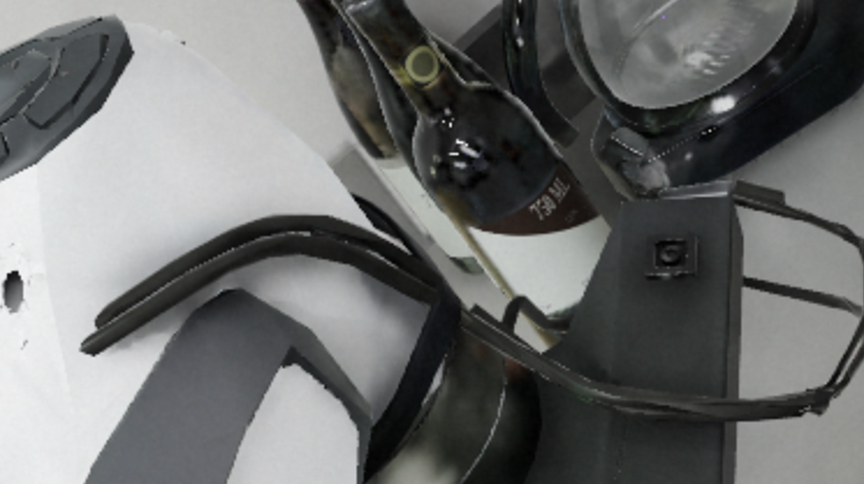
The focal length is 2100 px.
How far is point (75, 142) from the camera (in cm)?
48.1
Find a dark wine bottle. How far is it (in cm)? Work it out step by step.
Location: (513, 167)
Opposite edges: (421, 179), (525, 104)
Size in pixels = sqrt((525 - 421)**2 + (179 - 104)**2) = 128 px
Real size ~ 7.2 cm
Depth = focal length * real size / size in pixels = 2100 * 7.2 / 128 = 118.1 cm
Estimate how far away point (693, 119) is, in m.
1.363
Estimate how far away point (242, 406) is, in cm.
48.4
